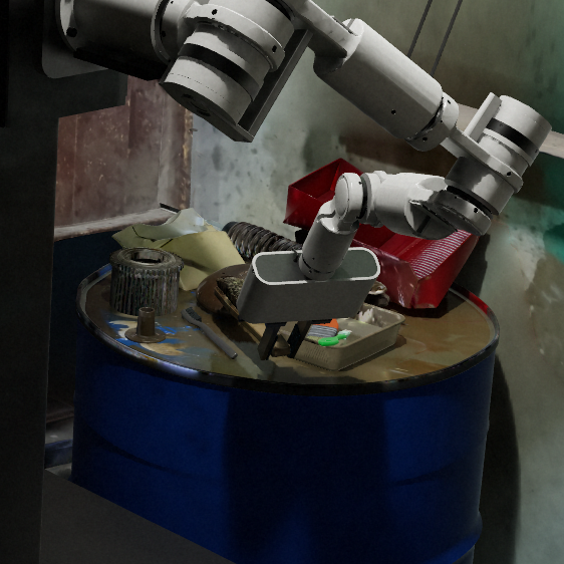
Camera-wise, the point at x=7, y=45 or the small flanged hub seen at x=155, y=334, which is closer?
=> The point at x=7, y=45
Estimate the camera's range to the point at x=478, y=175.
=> 8.0 feet
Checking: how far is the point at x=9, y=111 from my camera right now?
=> 8.0 feet
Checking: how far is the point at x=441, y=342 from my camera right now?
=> 10.3 feet
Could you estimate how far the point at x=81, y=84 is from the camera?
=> 8.2 feet
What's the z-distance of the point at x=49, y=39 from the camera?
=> 7.9 feet
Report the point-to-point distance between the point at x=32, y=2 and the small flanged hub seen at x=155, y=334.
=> 2.5 feet
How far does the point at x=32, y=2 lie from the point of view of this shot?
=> 7.9 feet
